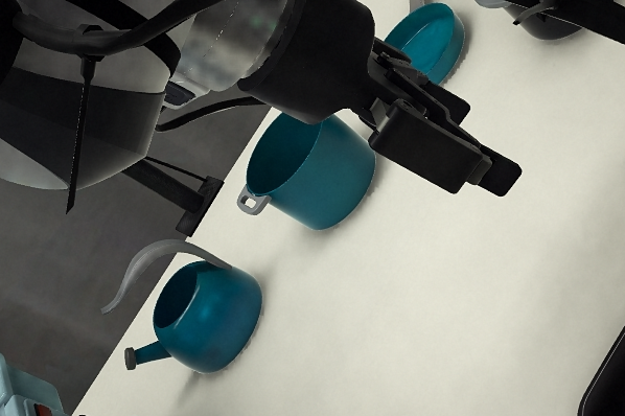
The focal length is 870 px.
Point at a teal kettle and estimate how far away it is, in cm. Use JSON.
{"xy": [195, 318], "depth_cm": 85.4}
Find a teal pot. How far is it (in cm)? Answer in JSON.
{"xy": [323, 185], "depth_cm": 83.3}
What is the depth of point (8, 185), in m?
1.17
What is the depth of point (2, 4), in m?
0.27
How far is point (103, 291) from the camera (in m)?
1.28
